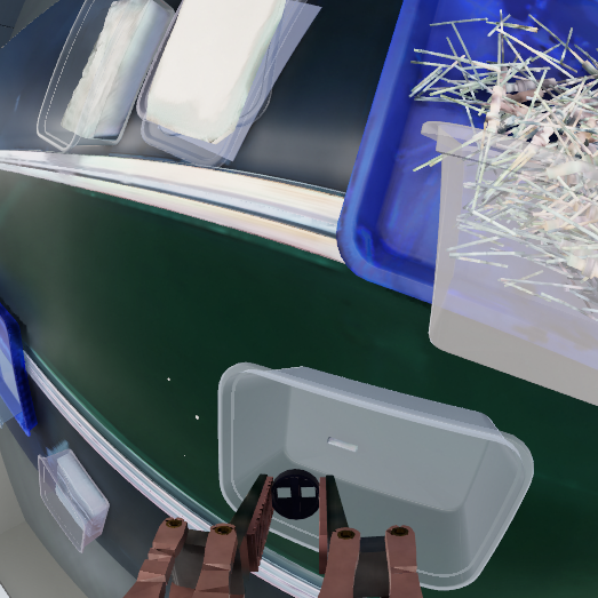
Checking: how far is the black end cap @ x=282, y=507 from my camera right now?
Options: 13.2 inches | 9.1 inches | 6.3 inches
6.3 inches
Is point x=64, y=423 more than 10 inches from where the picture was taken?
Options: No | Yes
Yes
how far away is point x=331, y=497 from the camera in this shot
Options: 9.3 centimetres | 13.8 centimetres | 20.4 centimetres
13.8 centimetres
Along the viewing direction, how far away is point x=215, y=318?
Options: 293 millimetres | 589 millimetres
293 millimetres
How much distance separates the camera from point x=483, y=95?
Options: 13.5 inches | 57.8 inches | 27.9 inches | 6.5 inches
6.5 inches
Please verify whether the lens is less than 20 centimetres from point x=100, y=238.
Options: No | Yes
No
